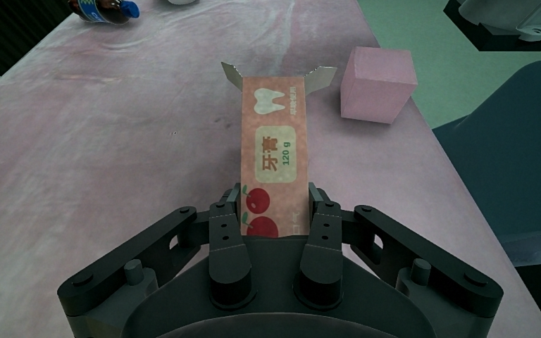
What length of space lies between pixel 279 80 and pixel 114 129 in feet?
0.883

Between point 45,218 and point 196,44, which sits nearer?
point 45,218

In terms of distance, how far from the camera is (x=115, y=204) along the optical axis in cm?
22.3

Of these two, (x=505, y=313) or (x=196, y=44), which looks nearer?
(x=505, y=313)

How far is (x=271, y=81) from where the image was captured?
14.6 centimetres

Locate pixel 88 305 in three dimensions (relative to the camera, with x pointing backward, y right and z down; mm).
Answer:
(-60, -56, 42)

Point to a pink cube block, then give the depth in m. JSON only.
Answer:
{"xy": [366, 78], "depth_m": 0.229}

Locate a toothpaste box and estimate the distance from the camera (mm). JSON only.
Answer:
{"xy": [285, 132], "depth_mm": 138}

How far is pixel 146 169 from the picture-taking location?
0.247m

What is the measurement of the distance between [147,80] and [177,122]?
128mm

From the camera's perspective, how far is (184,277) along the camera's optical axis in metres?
0.065

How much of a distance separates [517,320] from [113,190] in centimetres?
40.2

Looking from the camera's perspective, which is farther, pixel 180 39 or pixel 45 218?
pixel 180 39

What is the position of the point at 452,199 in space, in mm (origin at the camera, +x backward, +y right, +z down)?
(-214, 196, 33)

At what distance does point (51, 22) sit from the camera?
0.714 metres

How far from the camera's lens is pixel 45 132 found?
0.285 meters

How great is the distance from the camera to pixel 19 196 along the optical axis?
23.2 centimetres

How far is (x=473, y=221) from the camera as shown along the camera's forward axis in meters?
0.201

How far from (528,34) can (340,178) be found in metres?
0.433
